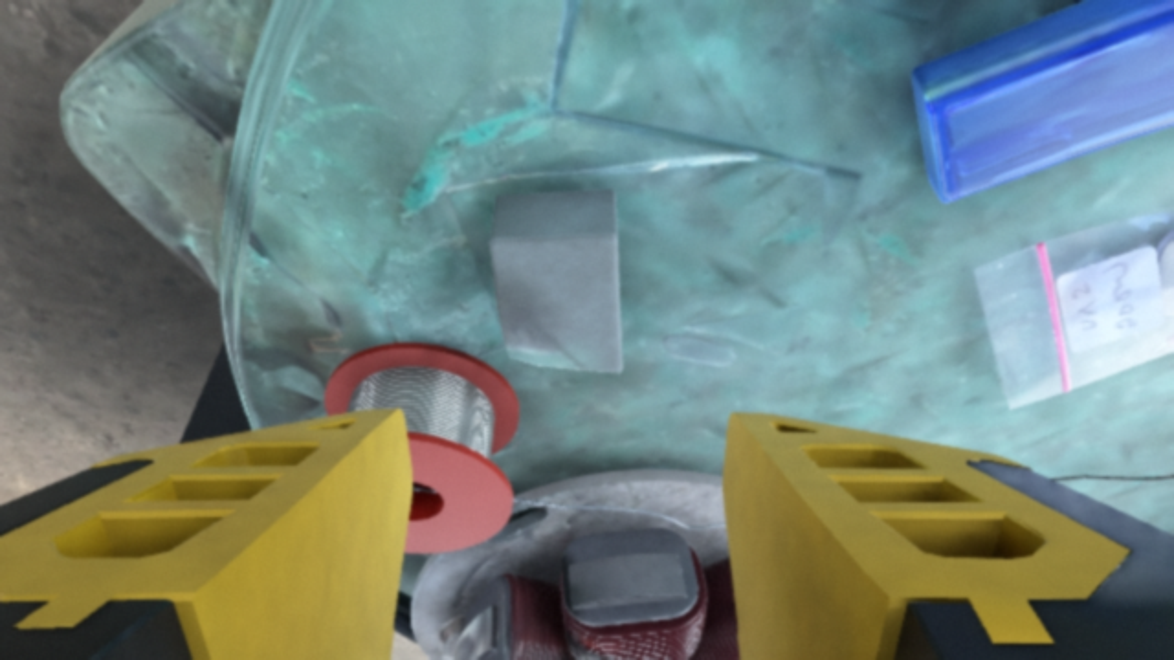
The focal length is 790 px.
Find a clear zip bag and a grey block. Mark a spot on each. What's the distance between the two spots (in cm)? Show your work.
Clear zip bag: pixel (1125, 274), depth ≈ 15.6 cm
Grey block: pixel (576, 277), depth ≈ 14.1 cm
Difference in the image plane ≈ 10.8 cm
Depth difference = 15.6 - 14.1 = 1.5 cm
Distance = √(difference in the image plane² + depth difference²) = √(10.8² + 1.5²) = 10.9 cm
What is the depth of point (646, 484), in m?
0.204
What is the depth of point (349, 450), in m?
0.085
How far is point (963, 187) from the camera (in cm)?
13.2
